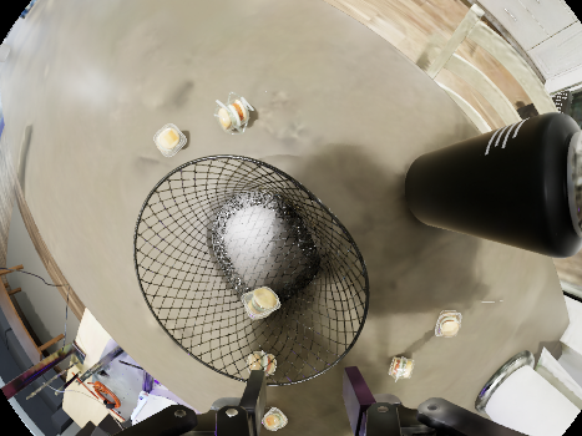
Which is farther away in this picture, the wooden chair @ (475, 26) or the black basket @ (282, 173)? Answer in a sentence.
Of the wooden chair @ (475, 26) and the black basket @ (282, 173), the more distant from the viewpoint is the wooden chair.
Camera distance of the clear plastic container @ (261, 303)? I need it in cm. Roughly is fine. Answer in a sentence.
The camera is separated from the clear plastic container @ (261, 303) by 24 centimeters.
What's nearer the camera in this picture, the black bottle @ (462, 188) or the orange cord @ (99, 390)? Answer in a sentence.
Between the black bottle @ (462, 188) and the orange cord @ (99, 390), the one closer to the camera is the black bottle.
